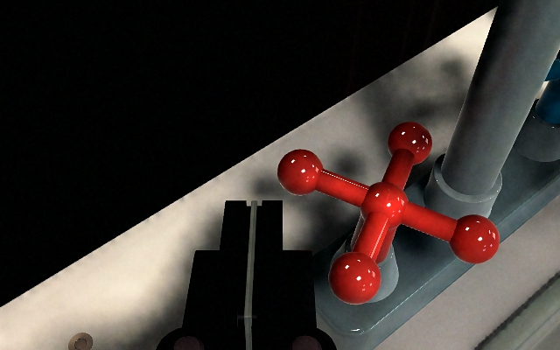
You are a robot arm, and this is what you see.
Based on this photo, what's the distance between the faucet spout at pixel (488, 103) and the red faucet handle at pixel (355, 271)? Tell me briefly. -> ~59 mm
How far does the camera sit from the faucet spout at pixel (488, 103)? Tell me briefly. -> Roughly 162 mm from the viewpoint.
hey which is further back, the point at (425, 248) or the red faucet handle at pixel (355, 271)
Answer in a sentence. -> The point at (425, 248) is further away.
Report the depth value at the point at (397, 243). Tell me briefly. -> 199 mm from the camera.
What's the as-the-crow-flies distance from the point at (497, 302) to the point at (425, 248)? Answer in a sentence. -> My estimate is 36 mm.
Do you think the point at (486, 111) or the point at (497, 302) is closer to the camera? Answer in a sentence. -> It's the point at (486, 111).
